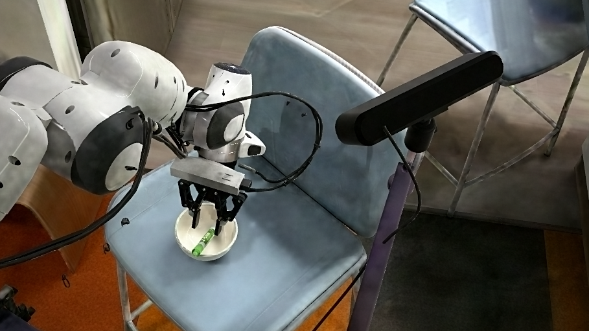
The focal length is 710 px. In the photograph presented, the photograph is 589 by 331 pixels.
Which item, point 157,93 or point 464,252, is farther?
point 464,252

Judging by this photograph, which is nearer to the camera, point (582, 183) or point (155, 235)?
point (155, 235)

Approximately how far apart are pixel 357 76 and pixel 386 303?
0.930 metres

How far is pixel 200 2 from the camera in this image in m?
2.891

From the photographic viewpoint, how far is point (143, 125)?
2.769ft

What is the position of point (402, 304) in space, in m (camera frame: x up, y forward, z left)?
(-0.419, 2.138, -0.325)

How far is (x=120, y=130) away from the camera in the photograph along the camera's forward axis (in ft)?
2.742

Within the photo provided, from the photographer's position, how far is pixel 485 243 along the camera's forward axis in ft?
7.491

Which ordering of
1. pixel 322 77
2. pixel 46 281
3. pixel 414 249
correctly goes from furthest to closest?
pixel 414 249 → pixel 46 281 → pixel 322 77

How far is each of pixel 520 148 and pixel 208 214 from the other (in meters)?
1.409

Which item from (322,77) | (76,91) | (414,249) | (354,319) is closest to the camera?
(354,319)

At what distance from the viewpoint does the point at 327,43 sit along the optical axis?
2.790 metres

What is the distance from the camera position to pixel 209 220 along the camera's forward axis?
5.055ft

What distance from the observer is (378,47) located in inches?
109.98

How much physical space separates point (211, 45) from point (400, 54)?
28.79 inches

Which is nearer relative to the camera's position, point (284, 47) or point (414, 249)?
point (284, 47)

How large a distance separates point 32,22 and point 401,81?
4.617ft

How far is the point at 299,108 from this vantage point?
60.51 inches

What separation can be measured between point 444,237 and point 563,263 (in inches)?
14.99

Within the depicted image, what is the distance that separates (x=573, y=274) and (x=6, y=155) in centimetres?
192.5

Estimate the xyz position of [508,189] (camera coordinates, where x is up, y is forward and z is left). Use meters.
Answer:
(-0.081, 2.416, -0.729)

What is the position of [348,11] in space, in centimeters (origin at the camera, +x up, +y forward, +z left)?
(62.5, 290.8, -22.2)

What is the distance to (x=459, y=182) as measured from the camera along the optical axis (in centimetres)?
221.6
